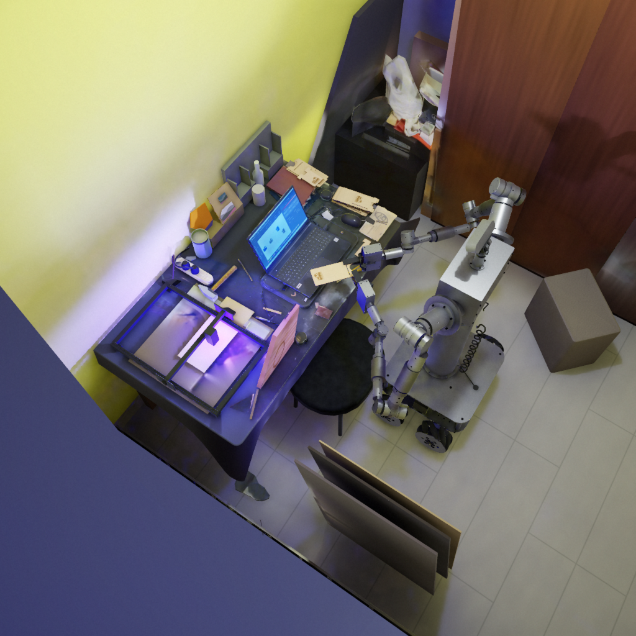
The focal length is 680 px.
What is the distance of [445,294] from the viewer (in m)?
2.68

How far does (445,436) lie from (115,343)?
65.31 inches

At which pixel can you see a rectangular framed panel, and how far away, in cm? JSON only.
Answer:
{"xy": [208, 390], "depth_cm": 290.5}

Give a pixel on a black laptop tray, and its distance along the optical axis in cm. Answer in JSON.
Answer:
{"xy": [274, 283], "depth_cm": 314.0}

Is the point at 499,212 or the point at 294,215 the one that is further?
the point at 294,215

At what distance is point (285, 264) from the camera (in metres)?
3.17

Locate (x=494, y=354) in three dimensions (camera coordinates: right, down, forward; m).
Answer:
(0.910, 0.190, 3.497)

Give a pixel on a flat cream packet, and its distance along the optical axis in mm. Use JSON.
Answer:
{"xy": [381, 212], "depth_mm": 3331}

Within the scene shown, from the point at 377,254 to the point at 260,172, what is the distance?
771 mm

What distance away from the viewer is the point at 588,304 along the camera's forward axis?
3510 mm

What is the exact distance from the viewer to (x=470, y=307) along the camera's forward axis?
2.65 m

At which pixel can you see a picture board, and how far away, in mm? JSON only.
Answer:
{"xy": [227, 197], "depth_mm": 3203}

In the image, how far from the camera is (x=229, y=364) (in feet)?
9.72

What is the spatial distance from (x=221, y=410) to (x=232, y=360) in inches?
9.39

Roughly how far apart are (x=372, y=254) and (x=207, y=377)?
903 mm

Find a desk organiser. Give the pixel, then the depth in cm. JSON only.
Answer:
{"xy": [244, 166], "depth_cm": 328.3}

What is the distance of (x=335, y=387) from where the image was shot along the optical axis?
3.22 m

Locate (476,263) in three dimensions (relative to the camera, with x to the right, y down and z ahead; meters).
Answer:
(0.610, -0.212, 2.622)

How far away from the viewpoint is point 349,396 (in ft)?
10.50

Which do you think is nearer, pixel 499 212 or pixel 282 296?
pixel 499 212

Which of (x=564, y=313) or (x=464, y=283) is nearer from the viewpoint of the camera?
(x=464, y=283)

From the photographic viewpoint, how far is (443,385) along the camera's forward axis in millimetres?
3419
